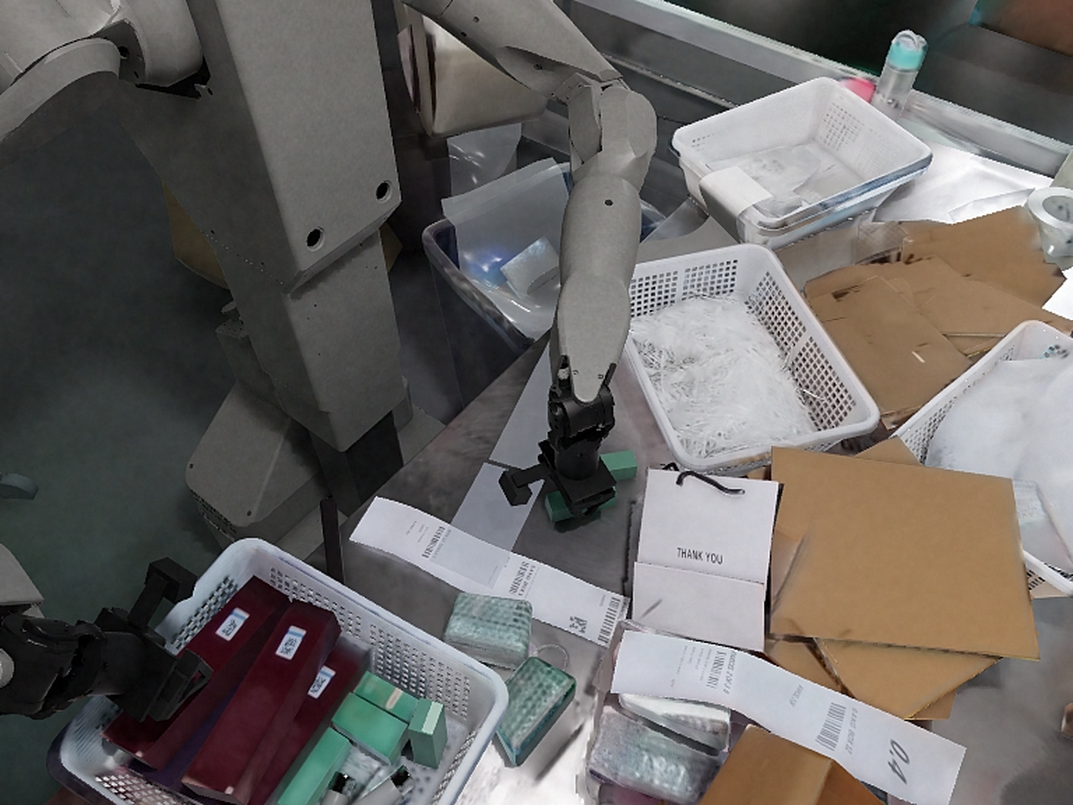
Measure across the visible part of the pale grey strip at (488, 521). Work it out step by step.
Real size ≈ 9.4 cm
Endpoints: (459, 507), (518, 535)
Apparent size = √((518 − 459)² + (535 − 507)²) = 65 px
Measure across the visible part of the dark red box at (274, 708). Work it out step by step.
Real size ≈ 7.5 cm
Endpoints: (239, 686), (293, 720)
Apparent size = √((293 − 239)² + (720 − 686)²) = 64 px
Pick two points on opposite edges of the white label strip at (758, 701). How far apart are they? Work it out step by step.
Real size ≈ 37.5 cm
Endpoints: (619, 650), (956, 775)
Apparent size = √((956 − 619)² + (775 − 650)²) = 359 px
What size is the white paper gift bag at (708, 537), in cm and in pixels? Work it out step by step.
Real size ≈ 19.9 cm
Endpoints: (694, 638), (718, 476)
Apparent size = √((718 − 694)² + (638 − 476)²) = 164 px
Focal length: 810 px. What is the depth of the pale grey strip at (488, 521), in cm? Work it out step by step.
Distance from the camera = focal length × real size / apparent size = 810 × 9.4 / 65 = 117.1 cm
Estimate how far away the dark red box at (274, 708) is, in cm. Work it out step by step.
Distance from the camera = focal length × real size / apparent size = 810 × 7.5 / 64 = 94.9 cm
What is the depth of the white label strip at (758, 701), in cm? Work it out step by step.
Distance from the camera = focal length × real size / apparent size = 810 × 37.5 / 359 = 84.6 cm
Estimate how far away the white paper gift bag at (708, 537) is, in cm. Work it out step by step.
Distance from the camera = focal length × real size / apparent size = 810 × 19.9 / 164 = 98.3 cm
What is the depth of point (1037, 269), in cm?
137.4
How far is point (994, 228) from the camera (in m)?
1.433
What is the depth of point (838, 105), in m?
1.645
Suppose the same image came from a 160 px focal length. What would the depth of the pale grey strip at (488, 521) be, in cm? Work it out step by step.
Distance from the camera = focal length × real size / apparent size = 160 × 9.4 / 65 = 23.1 cm
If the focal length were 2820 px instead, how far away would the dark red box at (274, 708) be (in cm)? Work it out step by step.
Distance from the camera = focal length × real size / apparent size = 2820 × 7.5 / 64 = 330.5 cm
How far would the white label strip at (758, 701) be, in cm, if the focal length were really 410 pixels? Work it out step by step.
Distance from the camera = focal length × real size / apparent size = 410 × 37.5 / 359 = 42.8 cm
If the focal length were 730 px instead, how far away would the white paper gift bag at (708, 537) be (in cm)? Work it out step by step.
Distance from the camera = focal length × real size / apparent size = 730 × 19.9 / 164 = 88.6 cm
